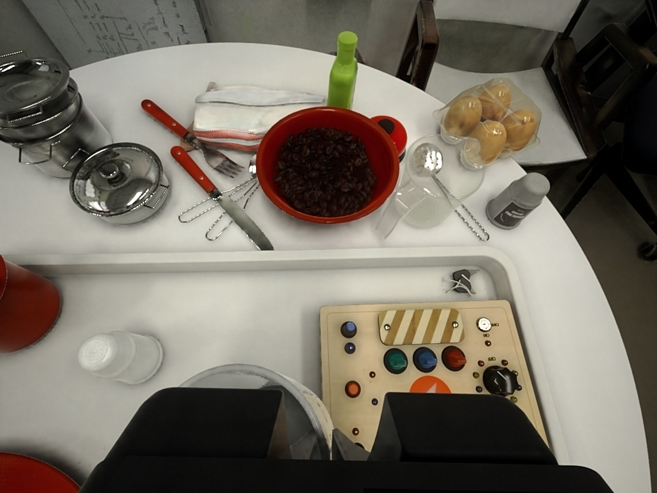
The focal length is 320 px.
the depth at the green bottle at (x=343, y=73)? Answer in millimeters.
376 millimeters.

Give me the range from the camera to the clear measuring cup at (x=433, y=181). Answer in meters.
0.405 meters.

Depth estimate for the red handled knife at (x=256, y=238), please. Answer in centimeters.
37.4 centimeters.

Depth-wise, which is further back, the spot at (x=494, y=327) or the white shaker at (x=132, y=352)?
The spot at (x=494, y=327).

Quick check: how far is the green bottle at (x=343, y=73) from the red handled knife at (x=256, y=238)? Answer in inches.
8.6 inches.

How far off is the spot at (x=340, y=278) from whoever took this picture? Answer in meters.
0.360 meters.

